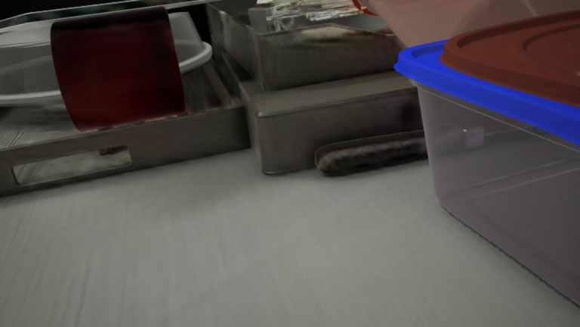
What's the 3D distance the point at 366,172 to the black handled utensil at 328,154?
A. 29 mm
B. 54 mm
C. 16 mm
A. 29 mm
Depth to the red lid at 522,60, please.
A. 472 mm
B. 968 mm
C. 230 mm
D. 1984 mm
C. 230 mm
Give me the range from the camera to the black handled utensil at 328,154.
A. 340 mm
B. 714 mm
A. 340 mm
